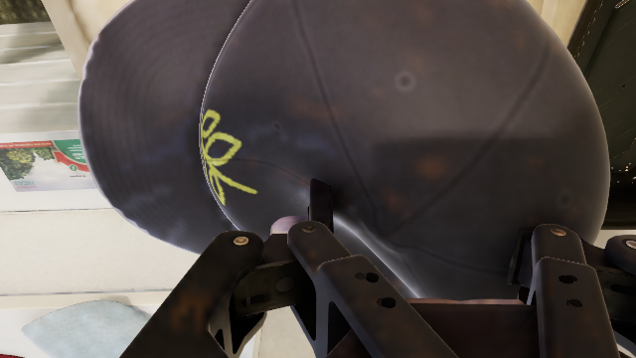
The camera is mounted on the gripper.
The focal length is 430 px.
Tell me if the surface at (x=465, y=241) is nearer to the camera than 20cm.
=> Yep
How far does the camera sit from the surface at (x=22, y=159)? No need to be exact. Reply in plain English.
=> 55cm or so.
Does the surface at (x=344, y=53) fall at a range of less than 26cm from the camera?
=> Yep
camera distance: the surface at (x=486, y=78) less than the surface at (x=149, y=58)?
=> Yep
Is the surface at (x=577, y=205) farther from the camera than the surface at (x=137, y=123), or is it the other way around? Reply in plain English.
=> The surface at (x=137, y=123) sits farther back.
